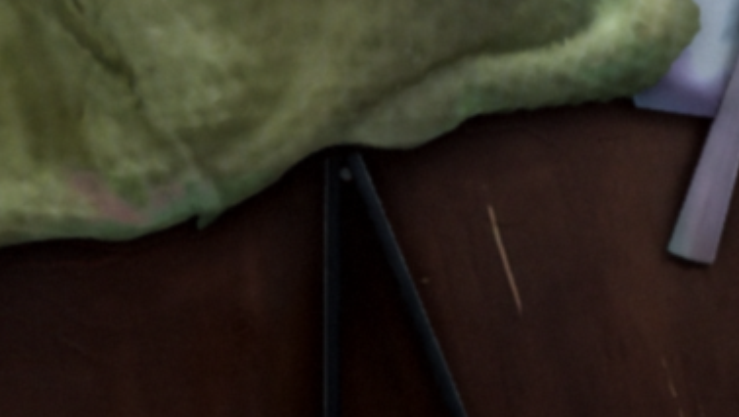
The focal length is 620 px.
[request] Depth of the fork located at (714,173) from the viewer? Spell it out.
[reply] twenty-six centimetres
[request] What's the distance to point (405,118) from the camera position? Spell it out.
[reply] twenty-three centimetres
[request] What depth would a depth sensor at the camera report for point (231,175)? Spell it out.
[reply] twenty-four centimetres
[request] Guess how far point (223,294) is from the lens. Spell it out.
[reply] twenty-six centimetres
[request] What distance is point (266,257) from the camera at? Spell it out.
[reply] twenty-six centimetres
